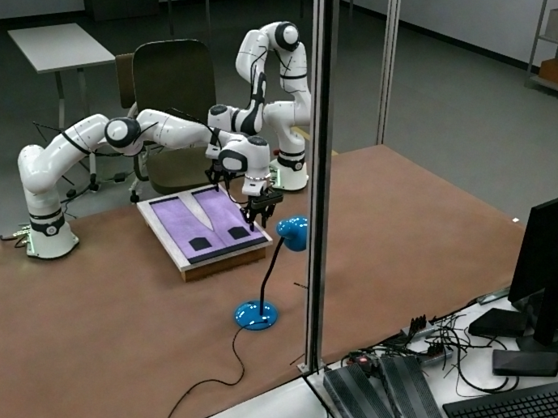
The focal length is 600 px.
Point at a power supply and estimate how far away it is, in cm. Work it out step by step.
Position in the image: (346, 388)
Endpoints: (341, 415), (377, 393)
Span in the image = √((377 − 341)² + (415 − 393)²) = 42 px
Physical span ≈ 11.7 cm
Depth = focal length × physical span ÷ span in the image = 600 × 11.7 ÷ 42 = 167.1 cm
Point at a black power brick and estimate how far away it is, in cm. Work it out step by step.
Position in the image: (535, 364)
Endpoints: (491, 362), (557, 364)
Span in the image = √((557 − 491)² + (364 − 362)²) = 66 px
Physical span ≈ 19.7 cm
Depth = focal length × physical span ÷ span in the image = 600 × 19.7 ÷ 66 = 179.1 cm
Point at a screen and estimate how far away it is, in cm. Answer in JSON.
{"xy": [553, 251], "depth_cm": 169.4}
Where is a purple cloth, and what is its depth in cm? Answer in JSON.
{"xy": [175, 212], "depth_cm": 237.2}
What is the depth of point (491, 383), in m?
1.77
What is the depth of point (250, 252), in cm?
223.1
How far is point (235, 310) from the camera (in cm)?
202.2
